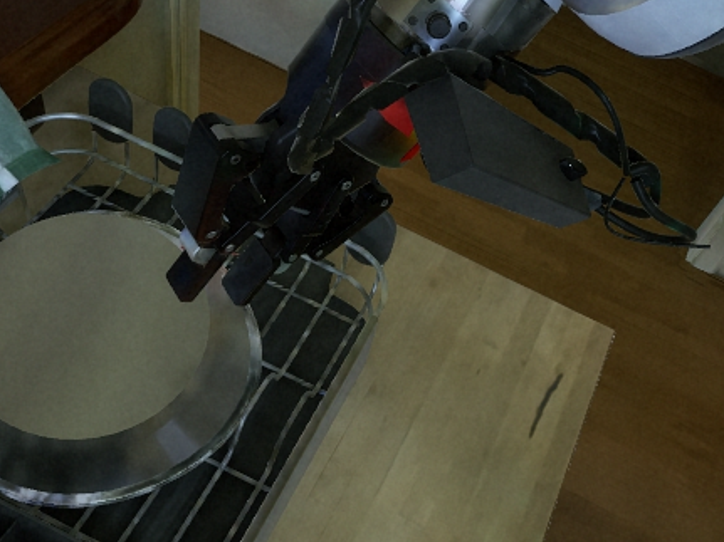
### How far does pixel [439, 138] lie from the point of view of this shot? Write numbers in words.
Twenty-nine centimetres

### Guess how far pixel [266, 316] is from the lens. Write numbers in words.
Sixty-six centimetres

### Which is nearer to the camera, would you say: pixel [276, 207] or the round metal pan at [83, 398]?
Pixel [276, 207]

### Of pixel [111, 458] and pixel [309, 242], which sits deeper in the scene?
Pixel [111, 458]

